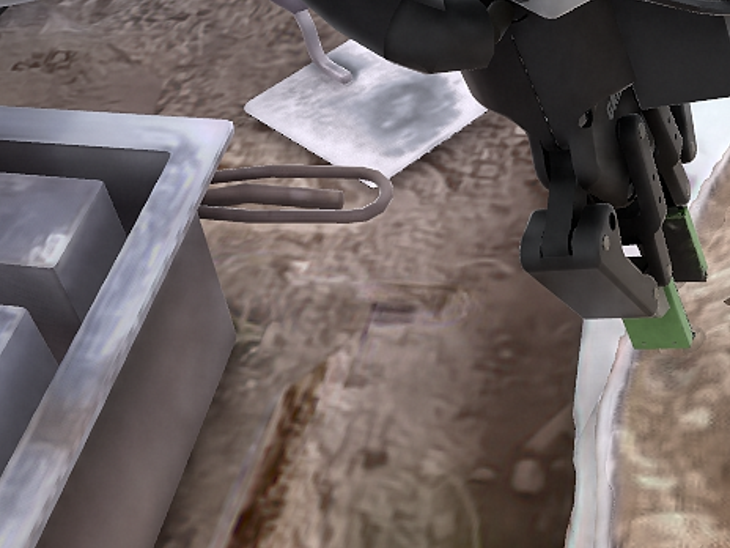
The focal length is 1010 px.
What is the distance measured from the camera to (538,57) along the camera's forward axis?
0.297 meters

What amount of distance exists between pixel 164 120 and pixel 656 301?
21.8 centimetres

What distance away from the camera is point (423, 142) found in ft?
1.908

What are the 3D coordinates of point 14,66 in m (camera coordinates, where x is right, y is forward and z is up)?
(-0.251, 0.739, 0.149)

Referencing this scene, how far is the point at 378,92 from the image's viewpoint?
0.627m

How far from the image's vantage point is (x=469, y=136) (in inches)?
23.39

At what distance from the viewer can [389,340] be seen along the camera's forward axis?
493 millimetres

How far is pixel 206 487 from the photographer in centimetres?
45.1

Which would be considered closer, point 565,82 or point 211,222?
point 565,82

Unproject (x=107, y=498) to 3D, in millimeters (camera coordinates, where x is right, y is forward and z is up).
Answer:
(-97, 387, -85)

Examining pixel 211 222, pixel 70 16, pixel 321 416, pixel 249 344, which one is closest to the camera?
pixel 321 416

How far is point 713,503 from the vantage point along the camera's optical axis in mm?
371

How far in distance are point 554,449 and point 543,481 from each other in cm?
1.6

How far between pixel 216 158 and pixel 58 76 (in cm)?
35.6

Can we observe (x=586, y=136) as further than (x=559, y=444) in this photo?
No

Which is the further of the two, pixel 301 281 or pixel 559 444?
pixel 301 281

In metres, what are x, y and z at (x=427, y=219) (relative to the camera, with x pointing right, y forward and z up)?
(0.034, 0.550, 0.030)

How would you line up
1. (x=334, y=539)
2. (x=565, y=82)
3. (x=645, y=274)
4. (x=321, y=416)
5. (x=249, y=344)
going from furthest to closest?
(x=249, y=344)
(x=321, y=416)
(x=334, y=539)
(x=645, y=274)
(x=565, y=82)

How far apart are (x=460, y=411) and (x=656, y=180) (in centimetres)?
16.3

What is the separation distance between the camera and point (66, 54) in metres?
0.734

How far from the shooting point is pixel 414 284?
516 millimetres

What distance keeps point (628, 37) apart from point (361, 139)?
1.025 feet

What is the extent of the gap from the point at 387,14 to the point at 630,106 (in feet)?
0.396
